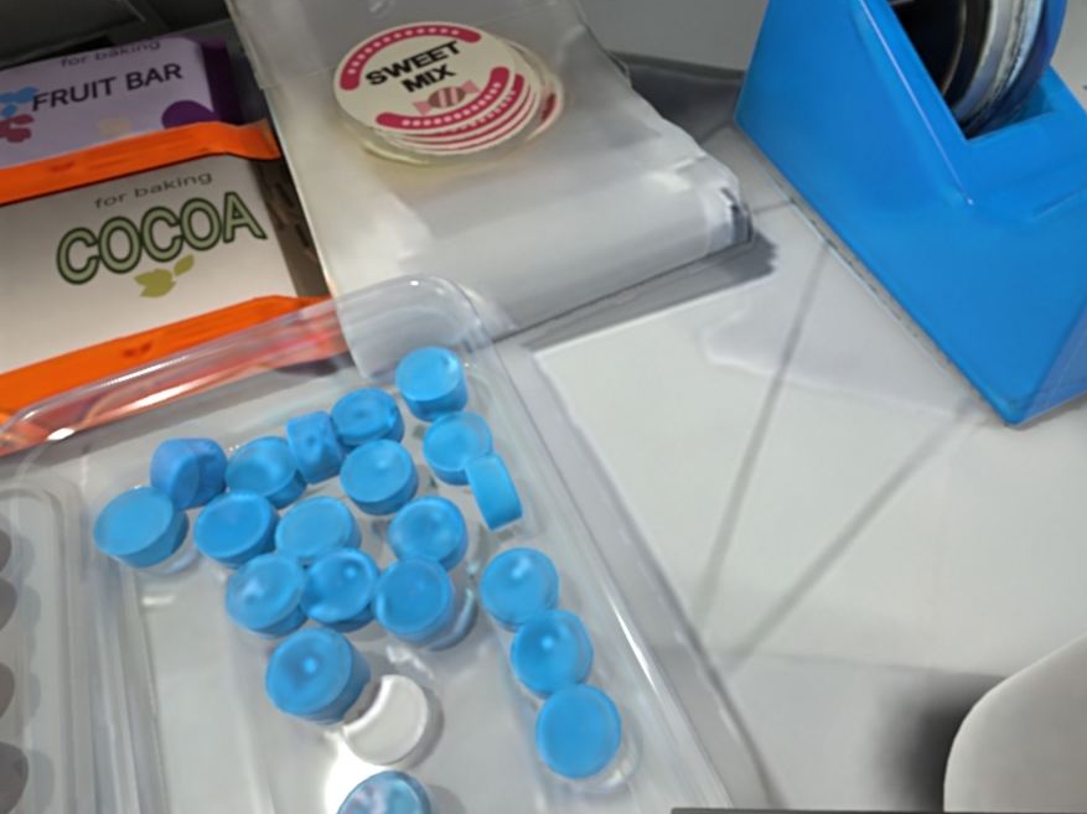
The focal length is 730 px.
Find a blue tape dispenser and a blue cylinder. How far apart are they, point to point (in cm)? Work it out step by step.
Blue tape dispenser: at (834, 97), depth ≈ 23.6 cm
Blue cylinder: at (589, 747), depth ≈ 15.6 cm
Difference across the image ≈ 18.6 cm
Depth difference = 23.6 - 15.6 = 8.0 cm
Distance = √(difference across the image² + depth difference²) = √(18.6² + 8.0²) = 20.2 cm
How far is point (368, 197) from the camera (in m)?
0.239
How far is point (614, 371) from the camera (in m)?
0.226
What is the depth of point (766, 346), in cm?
23.1
